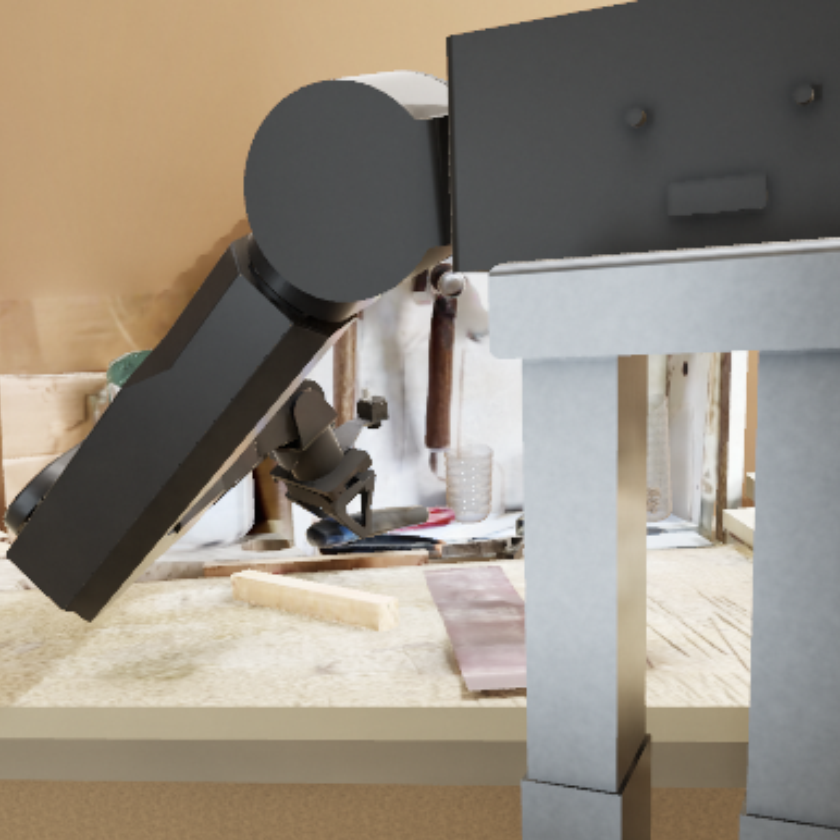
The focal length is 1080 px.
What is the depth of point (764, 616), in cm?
44.0
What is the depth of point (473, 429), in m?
1.470
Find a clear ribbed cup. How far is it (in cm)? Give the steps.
Pixel: (471, 497)
Edges: (468, 443), (468, 524)
Apparent size = 524 - 443 = 81 px
Actual size ≈ 11.4 cm
Distance = focal length * actual size / apparent size = 1080 * 11.4 / 81 = 152.0 cm
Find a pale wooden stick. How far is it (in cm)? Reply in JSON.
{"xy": [371, 608], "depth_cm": 98.9}
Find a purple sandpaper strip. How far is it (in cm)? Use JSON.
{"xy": [486, 656], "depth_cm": 89.9}
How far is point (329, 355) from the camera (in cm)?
145.8
